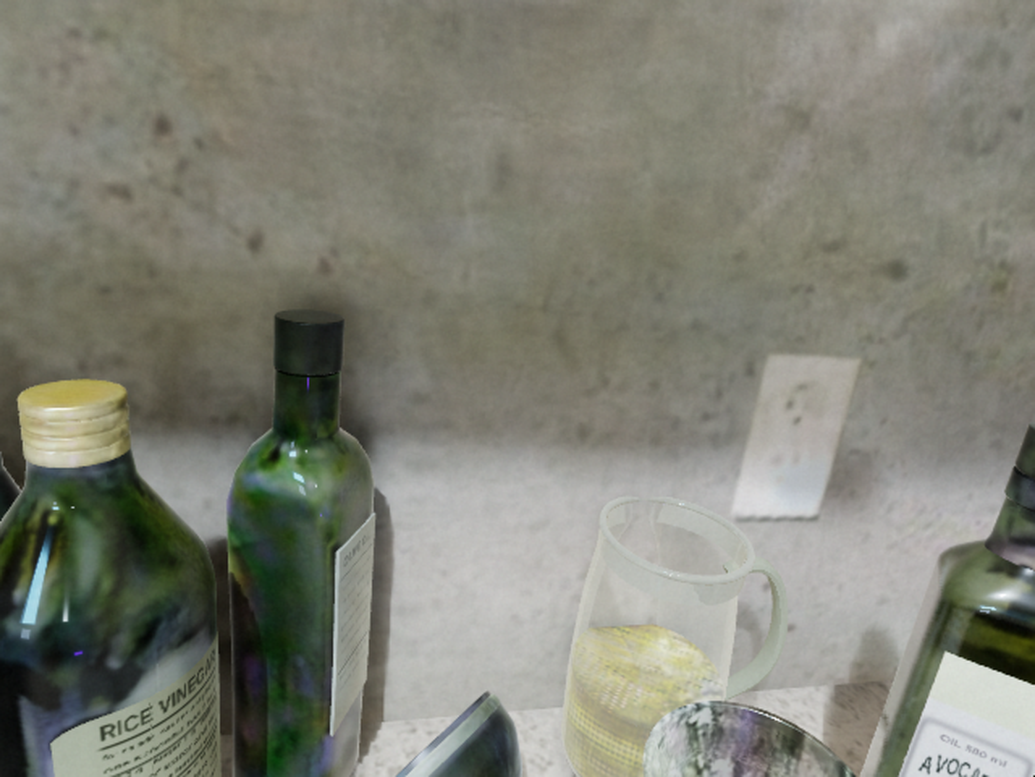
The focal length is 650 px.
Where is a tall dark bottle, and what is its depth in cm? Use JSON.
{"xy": [275, 633], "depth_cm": 31.5}
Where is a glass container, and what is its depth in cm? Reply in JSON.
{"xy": [673, 661], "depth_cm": 34.4}
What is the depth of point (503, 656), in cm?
42.6
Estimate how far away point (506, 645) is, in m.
0.424
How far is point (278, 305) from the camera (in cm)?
32.8
